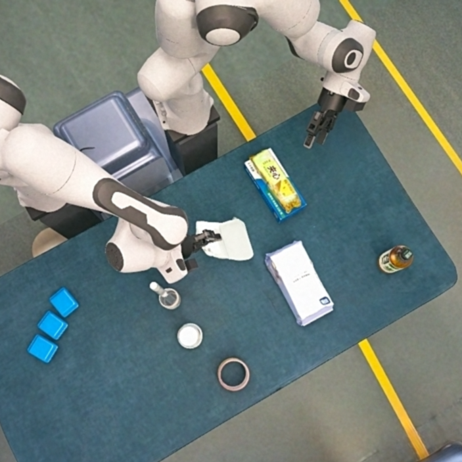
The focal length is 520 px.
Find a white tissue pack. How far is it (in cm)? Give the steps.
Location: (294, 265)
Opposite edges: (281, 248), (317, 318)
Size in the image = √((317 - 281)² + (318 - 248)²) = 79 px
True size ≈ 23.5 cm
Distance from the camera = focal length · true size / size in the image = 520 · 23.5 / 79 = 154.7 cm
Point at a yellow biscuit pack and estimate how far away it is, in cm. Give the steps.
Location: (286, 197)
Opposite edges: (258, 153), (293, 207)
Size in the image = √((293 - 258)² + (207 - 153)²) = 64 px
True size ≈ 19.6 cm
Distance from the camera = focal length · true size / size in the image = 520 · 19.6 / 64 = 159.2 cm
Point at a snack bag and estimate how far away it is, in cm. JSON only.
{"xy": [232, 238], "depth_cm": 148.9}
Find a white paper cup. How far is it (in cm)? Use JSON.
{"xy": [188, 332], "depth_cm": 150.0}
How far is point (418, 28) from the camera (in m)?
2.569
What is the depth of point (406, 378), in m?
2.299
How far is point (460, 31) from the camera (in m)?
2.570
